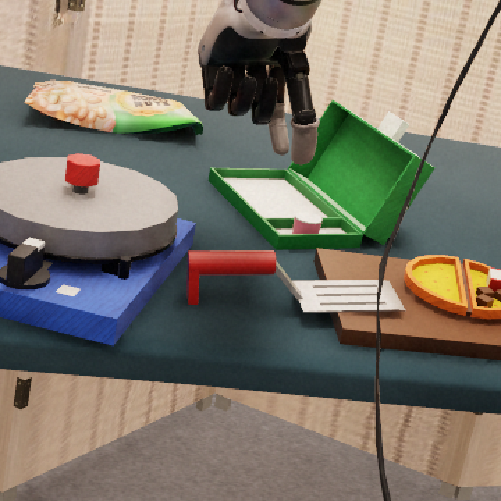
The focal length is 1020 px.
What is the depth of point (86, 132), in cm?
115.5
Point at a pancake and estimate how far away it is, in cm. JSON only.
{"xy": [427, 274], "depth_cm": 92.4}
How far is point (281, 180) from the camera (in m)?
1.129
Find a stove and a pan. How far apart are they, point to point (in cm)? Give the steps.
Stove: pixel (52, 288), depth ≈ 74.9 cm
Pan: pixel (81, 259), depth ≈ 77.3 cm
Difference in the image plane ≈ 2.6 cm
Depth difference = 77.3 − 74.9 = 2.4 cm
Distance = √(difference in the image plane² + depth difference²) = √(2.6² + 2.4²) = 3.5 cm
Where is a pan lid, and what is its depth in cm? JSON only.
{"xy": [75, 224], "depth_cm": 77.3}
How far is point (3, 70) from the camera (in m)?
1.314
